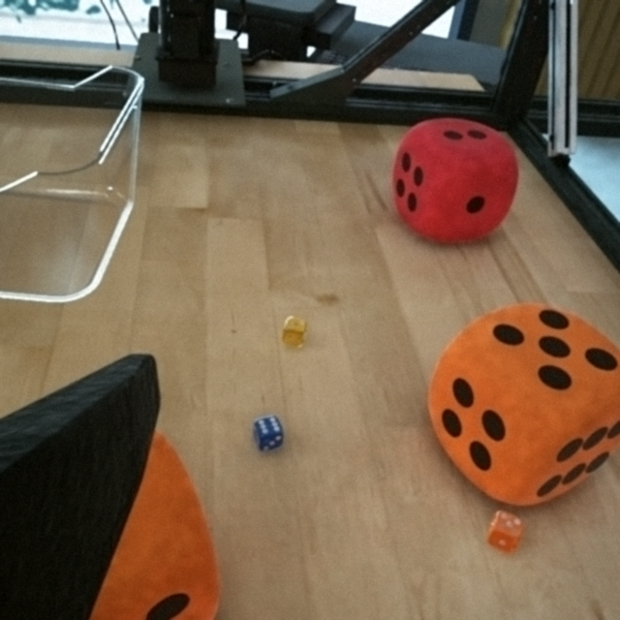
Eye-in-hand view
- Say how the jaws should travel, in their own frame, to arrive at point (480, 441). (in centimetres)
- right by 6.8 cm, then down by 14.1 cm, then forward by 18.7 cm
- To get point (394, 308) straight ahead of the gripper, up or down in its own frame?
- down
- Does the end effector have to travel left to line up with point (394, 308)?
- no
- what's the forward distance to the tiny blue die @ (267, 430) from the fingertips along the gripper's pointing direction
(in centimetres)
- 20.0 cm
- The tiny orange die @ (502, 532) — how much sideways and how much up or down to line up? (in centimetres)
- right by 7.6 cm, then down by 17.4 cm
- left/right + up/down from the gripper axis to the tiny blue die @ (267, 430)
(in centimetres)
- left by 4.4 cm, then down by 14.7 cm
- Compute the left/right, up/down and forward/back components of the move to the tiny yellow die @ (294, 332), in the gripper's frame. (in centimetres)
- left by 3.3 cm, then down by 12.7 cm, then forward by 28.3 cm
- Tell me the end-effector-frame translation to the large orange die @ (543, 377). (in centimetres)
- right by 9.3 cm, then down by 9.9 cm, then forward by 18.0 cm
